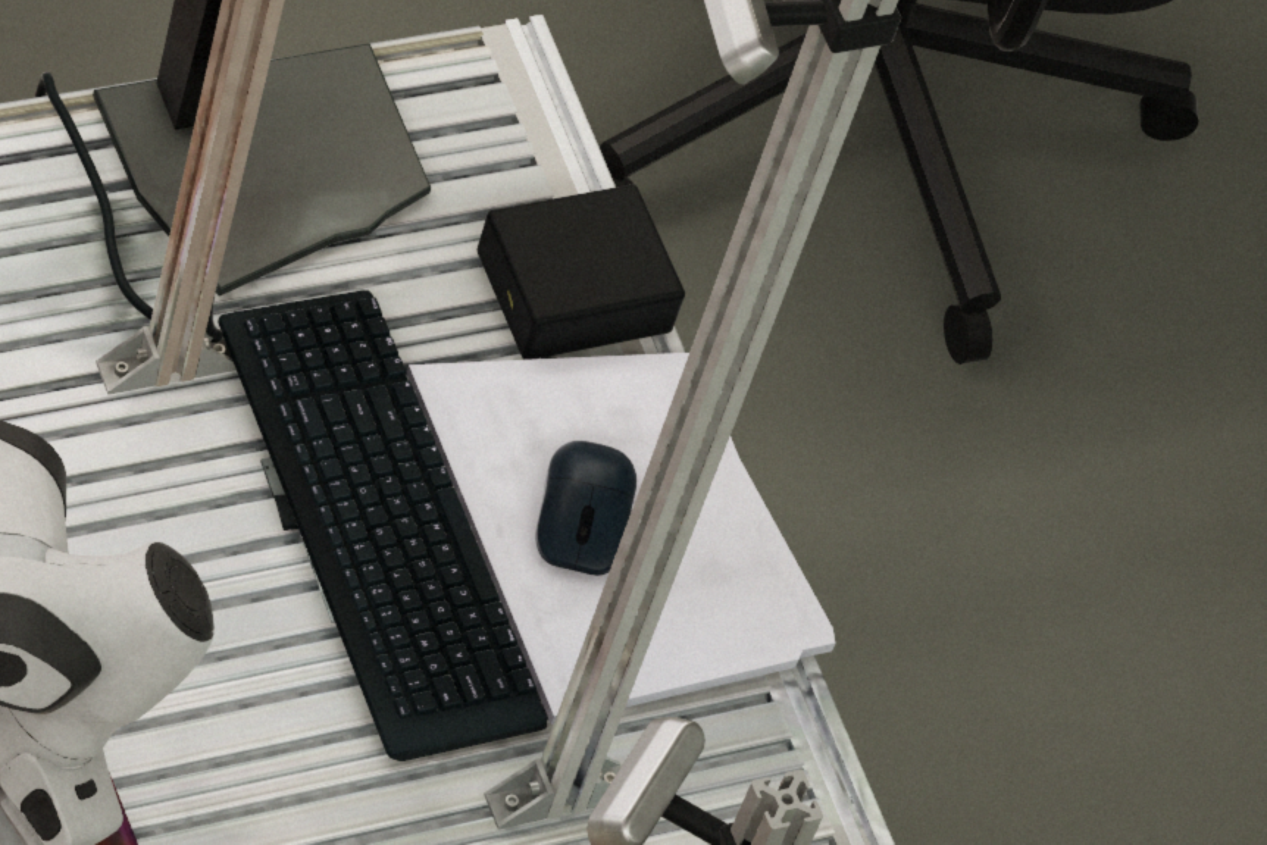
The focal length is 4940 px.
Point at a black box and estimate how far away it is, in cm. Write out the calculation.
Position in the image: (576, 253)
Edge pixels: (492, 288), (668, 254)
Apparent size = √((668 - 492)² + (288 - 254)²) = 179 px
Actual size ≈ 13.0 cm
Depth = focal length × actual size / apparent size = 4940 × 13.0 / 179 = 358.8 cm
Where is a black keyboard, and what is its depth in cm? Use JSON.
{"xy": [341, 475], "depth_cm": 345.7}
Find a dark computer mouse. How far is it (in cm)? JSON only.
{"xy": [581, 507], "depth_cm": 344.8}
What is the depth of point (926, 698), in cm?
437.9
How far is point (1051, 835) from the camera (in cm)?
432.0
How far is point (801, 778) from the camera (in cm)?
254.7
